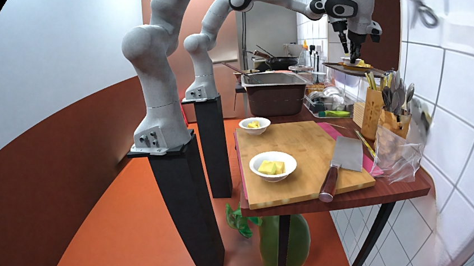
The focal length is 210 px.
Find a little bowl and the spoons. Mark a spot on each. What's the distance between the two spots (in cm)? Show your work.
Little bowl: at (271, 157), depth ≈ 45.6 cm
Spoons: at (394, 96), depth ≈ 42.6 cm
Offset in the image plane ≈ 34.9 cm
Depth offset = 45.6 - 42.6 = 3.0 cm
Total distance = √(offset in the image plane² + depth offset²) = √(34.9² + 3.0²) = 35.0 cm
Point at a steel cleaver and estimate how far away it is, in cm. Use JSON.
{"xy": [347, 146], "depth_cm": 53.2}
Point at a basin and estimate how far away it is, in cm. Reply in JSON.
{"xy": [288, 94], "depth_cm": 73.0}
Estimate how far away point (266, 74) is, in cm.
95.8
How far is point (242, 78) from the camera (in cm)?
84.0
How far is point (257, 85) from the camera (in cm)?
68.7
